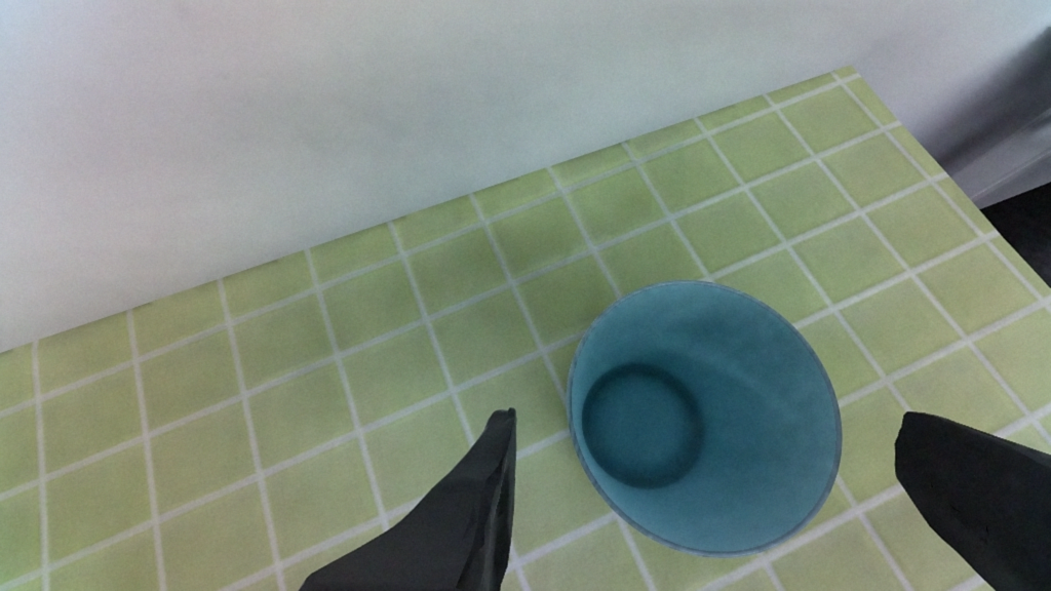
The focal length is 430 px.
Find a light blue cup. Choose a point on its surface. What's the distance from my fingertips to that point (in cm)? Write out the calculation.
Where the fingertips would meet: at (709, 442), depth ≈ 11.6 cm
Light blue cup: at (679, 381), depth ≈ 19.9 cm
Forward = object depth − fingertip depth = 19.9 − 11.6 = 8.3 cm
Right of the fingertips ≈ 2.2 cm
Down from the fingertips ≈ 0.0 cm
Total distance = √(forward² + right² + down²) = √(8.3² + 2.2² + 0.0²) = 8.6 cm
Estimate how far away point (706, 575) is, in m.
0.178
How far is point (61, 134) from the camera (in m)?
0.138
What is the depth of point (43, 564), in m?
0.187
